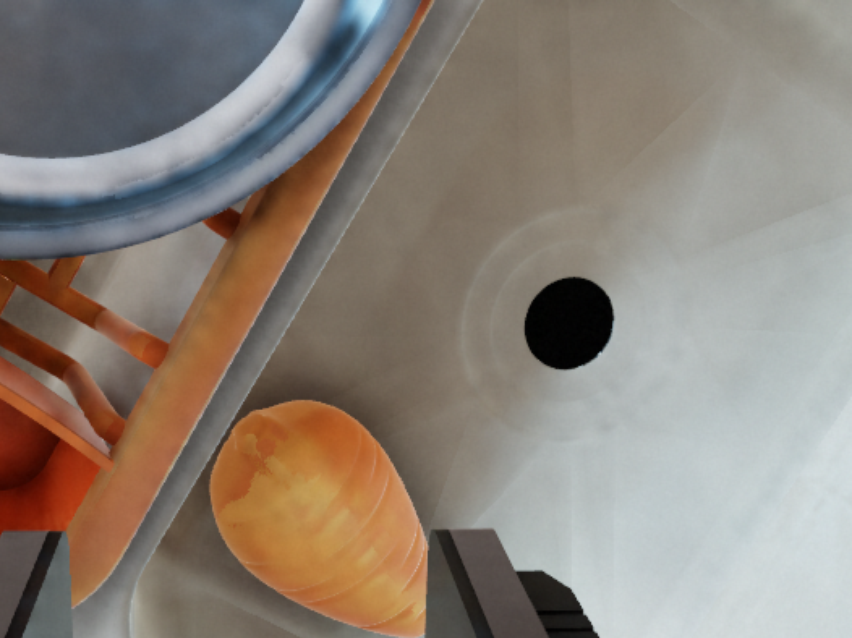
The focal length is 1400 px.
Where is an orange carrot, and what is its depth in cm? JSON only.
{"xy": [332, 525], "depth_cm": 24.0}
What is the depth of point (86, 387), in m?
0.21
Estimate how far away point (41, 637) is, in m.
0.14
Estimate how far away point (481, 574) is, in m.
0.14
